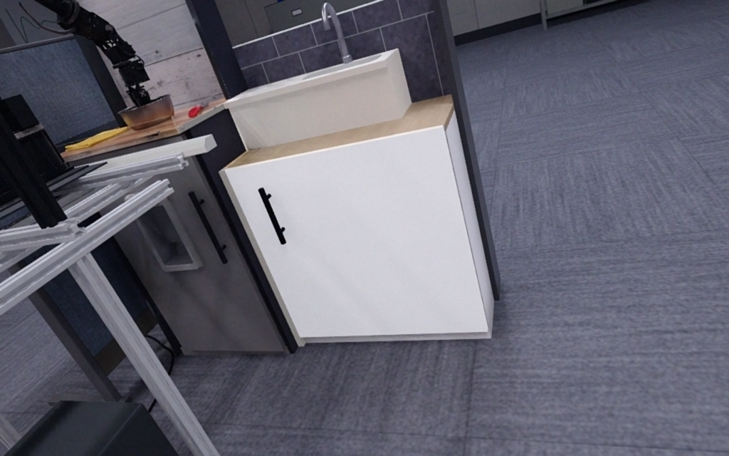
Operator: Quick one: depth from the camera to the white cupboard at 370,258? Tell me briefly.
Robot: Roughly 97.1 centimetres.
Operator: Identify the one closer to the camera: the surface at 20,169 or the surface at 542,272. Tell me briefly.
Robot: The nearer one is the surface at 20,169.
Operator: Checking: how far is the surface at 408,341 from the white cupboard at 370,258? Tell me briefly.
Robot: Somewhere around 23.9 centimetres.
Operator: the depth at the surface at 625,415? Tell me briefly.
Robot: Its depth is about 76.5 centimetres.
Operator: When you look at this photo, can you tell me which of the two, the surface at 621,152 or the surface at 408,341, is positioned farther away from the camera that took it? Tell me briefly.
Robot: The surface at 621,152, by depth.
